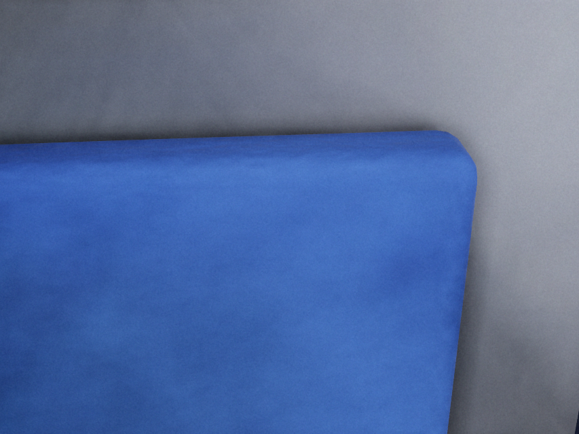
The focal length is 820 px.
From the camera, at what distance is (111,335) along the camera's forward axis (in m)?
0.110

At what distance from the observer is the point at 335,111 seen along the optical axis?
11.6 centimetres

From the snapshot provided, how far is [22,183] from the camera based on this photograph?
10.3 cm

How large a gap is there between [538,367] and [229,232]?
0.190 feet

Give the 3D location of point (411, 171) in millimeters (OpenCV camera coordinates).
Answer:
(15, -6, 102)

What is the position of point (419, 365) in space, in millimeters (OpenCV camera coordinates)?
(17, 20, 111)

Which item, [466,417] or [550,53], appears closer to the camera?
[550,53]

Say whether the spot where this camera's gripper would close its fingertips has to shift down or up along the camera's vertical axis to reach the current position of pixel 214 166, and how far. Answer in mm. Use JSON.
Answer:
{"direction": "up", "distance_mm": 20}

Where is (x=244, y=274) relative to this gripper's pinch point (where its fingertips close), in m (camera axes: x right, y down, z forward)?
(0.006, -0.006, 0.003)

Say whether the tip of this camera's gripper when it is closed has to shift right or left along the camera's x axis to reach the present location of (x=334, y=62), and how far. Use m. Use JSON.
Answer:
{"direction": "right", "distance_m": 0.018}

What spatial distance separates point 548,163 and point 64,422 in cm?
7.8

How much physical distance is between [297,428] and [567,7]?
6.8cm

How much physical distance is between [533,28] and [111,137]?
0.198 feet

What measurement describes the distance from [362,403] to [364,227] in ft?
0.085

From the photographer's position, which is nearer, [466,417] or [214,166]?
[214,166]

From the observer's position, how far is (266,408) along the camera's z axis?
113 millimetres

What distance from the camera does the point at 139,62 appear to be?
0.114 meters

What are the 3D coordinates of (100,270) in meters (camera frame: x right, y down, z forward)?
(-0.025, 0.007, 0.106)

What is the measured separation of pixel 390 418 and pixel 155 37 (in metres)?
0.062

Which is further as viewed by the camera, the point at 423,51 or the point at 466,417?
the point at 466,417

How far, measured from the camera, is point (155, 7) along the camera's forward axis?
0.365 feet

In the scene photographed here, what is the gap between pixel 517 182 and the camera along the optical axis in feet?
0.394

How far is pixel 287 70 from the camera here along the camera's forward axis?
114 mm

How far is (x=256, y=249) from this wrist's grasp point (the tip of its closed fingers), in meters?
0.012

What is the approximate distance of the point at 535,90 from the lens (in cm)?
11.5
